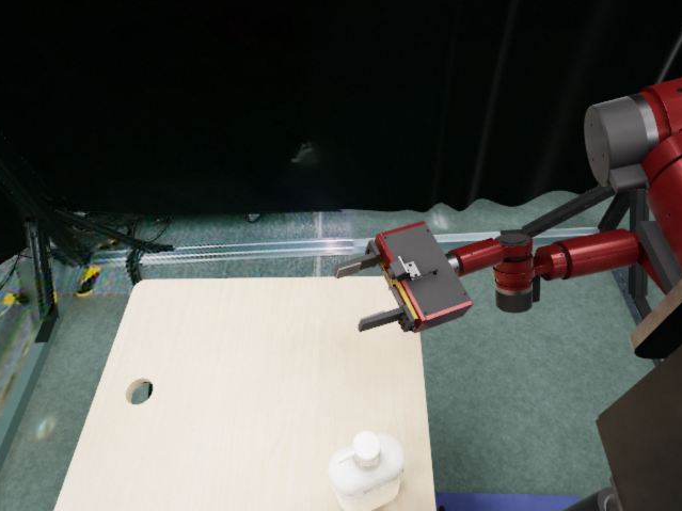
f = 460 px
> What distance separates the point at <101, 509> from the camera? [centimeters] No need to be exact.
72
> Work out which of the point at <669, 195> and the point at <408, 379> is closer to the camera.
point at <669, 195>
> Camera-to-point at <269, 488> range? [centimeters] No need to be exact.
72
